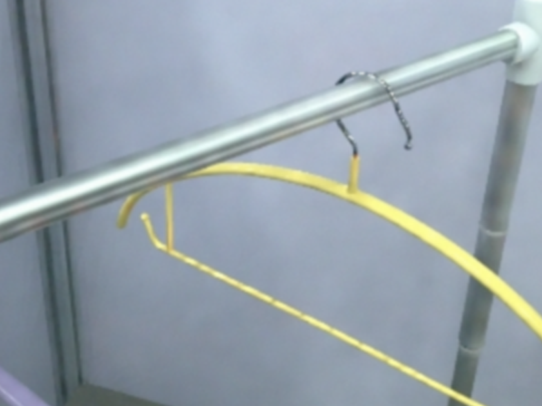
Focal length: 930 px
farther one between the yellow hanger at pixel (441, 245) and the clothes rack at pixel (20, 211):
The yellow hanger
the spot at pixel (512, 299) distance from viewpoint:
529 mm
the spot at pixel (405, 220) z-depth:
555 mm
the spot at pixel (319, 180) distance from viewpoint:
586 mm
